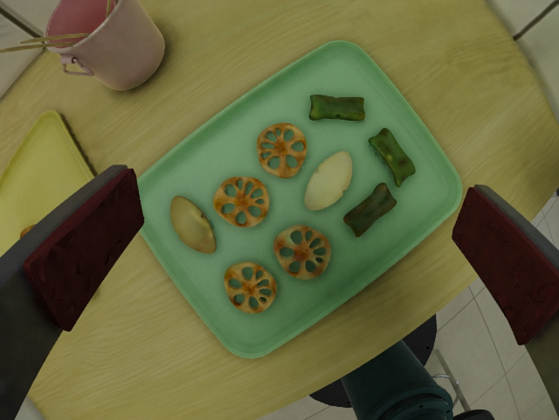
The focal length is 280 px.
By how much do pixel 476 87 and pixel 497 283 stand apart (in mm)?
343

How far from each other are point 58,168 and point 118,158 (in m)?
0.095

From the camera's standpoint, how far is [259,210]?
27.3cm

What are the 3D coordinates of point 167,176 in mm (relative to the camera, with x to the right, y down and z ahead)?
(-115, -34, 275)

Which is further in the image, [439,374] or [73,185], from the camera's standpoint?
[439,374]

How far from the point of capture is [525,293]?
3.9 centimetres

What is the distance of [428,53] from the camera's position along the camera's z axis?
0.274 metres

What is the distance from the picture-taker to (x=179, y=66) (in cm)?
27.8

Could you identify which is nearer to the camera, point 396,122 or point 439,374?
point 396,122

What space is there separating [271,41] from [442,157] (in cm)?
22.3

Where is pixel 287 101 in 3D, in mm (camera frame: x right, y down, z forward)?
(8, -109, 273)

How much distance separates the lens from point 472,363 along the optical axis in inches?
39.42

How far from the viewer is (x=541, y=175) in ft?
0.889

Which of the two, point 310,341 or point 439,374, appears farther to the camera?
point 439,374

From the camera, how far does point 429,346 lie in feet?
2.409

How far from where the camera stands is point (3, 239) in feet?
0.915

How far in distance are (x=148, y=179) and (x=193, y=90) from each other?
106 mm
